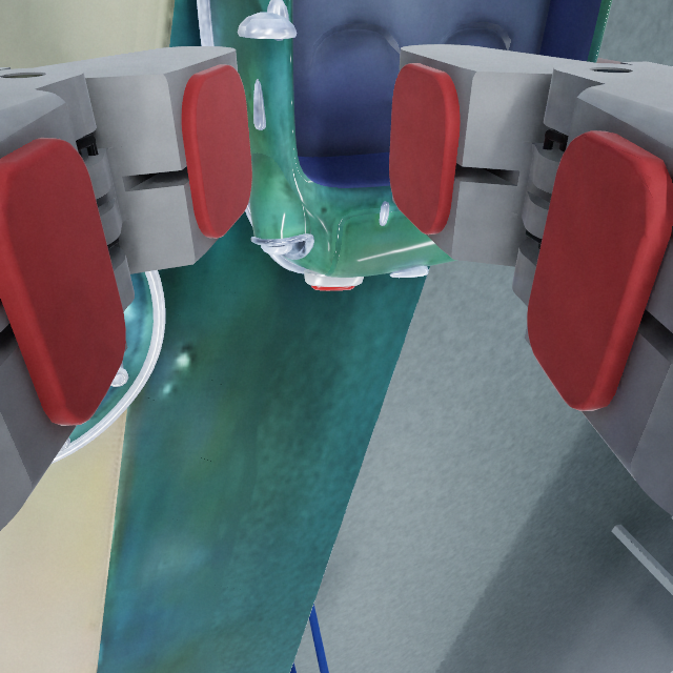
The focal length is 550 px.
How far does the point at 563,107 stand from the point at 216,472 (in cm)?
26.3

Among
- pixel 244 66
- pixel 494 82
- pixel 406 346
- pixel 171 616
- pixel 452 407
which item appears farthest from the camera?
pixel 452 407

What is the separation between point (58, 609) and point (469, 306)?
118.6 cm

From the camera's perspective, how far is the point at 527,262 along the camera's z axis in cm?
9.5

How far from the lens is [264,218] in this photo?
0.17 meters

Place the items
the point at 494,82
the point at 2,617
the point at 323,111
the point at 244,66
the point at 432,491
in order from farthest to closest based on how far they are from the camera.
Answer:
the point at 432,491
the point at 2,617
the point at 323,111
the point at 244,66
the point at 494,82

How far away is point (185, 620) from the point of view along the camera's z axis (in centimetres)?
36.0

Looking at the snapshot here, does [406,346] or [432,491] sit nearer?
[406,346]

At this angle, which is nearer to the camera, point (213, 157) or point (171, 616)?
point (213, 157)

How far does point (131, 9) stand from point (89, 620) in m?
0.31

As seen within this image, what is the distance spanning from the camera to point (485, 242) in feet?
0.35

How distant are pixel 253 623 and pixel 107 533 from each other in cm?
16.0

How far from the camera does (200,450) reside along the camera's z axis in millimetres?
286

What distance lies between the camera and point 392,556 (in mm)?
1861

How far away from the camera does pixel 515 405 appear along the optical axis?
5.463 feet

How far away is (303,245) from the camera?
0.625 ft

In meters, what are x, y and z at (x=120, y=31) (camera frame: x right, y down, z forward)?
(-0.068, -0.096, 0.174)

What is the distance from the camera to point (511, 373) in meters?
1.57

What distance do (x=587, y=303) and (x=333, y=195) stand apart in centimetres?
12.1

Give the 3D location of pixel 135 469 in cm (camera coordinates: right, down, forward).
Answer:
(-10.1, 6.7, 27.6)

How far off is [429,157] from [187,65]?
4.7 cm

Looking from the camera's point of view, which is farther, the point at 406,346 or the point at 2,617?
the point at 406,346

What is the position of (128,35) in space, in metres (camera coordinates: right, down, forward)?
(-0.066, -0.096, 0.175)
